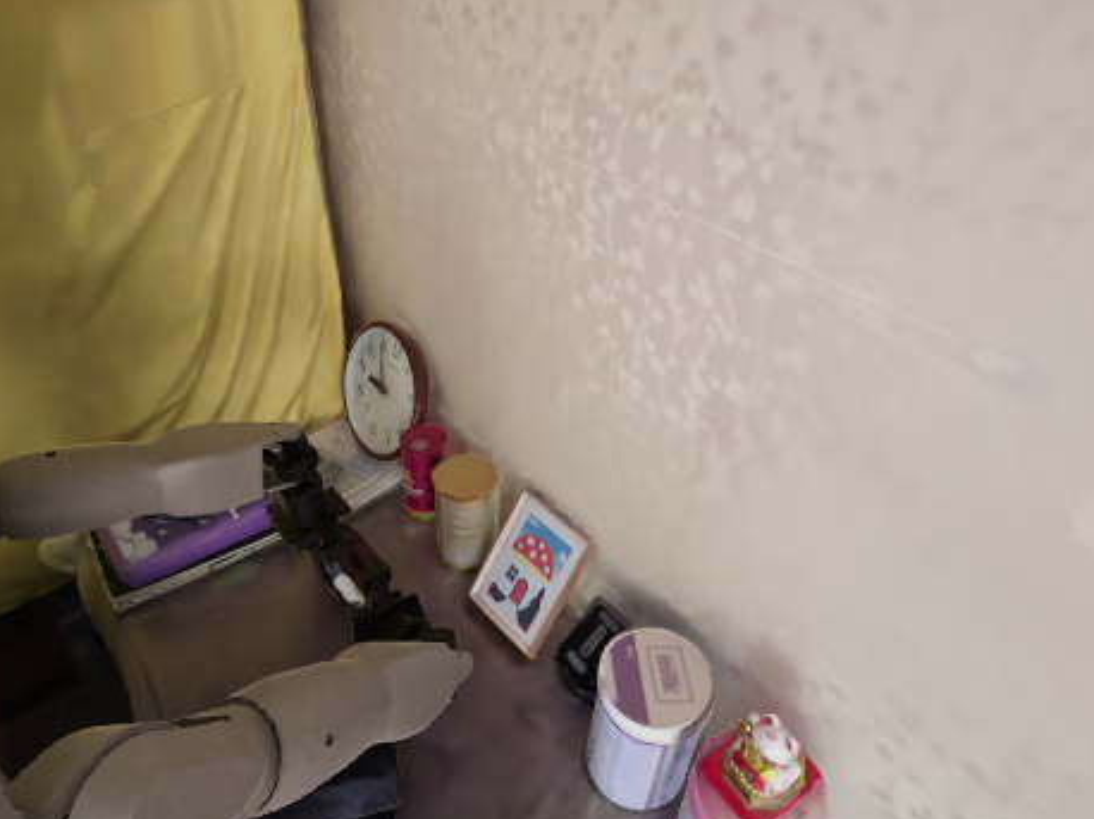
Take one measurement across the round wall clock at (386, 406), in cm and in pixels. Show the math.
Physical span ≈ 25.9 cm
Edge pixels: (386, 320), (386, 463)
Apparent span = 463 − 320 = 143 px
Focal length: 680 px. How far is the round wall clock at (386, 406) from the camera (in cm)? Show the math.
Distance = focal length × physical span / apparent span = 680 × 25.9 / 143 = 123.2 cm
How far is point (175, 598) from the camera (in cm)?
103.2
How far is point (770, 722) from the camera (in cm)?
65.4
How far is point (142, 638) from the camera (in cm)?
97.1
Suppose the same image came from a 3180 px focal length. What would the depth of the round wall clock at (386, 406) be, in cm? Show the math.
Distance = focal length × physical span / apparent span = 3180 × 25.9 / 143 = 576.0 cm
